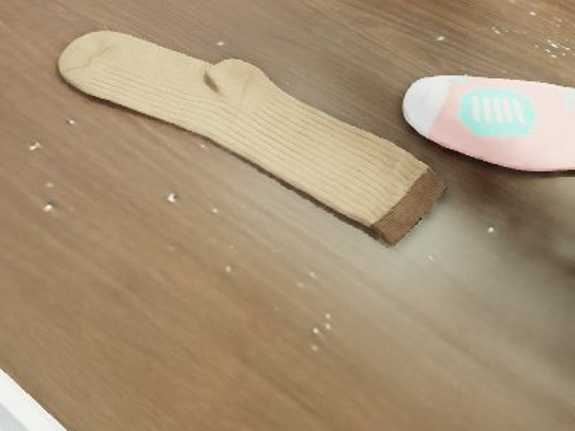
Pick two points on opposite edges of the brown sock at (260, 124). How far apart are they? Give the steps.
Actual size ≈ 31.1 cm
Opposite edges: (84, 36), (428, 209)
Size in pixels = √((428 − 84)² + (209 − 36)²) = 385 px
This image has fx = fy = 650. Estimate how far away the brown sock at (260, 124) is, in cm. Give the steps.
Depth = focal length × actual size ÷ size in pixels = 650 × 31.1 ÷ 385 = 52.5 cm
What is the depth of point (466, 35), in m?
0.586
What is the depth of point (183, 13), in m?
0.588
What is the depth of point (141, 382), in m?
0.383
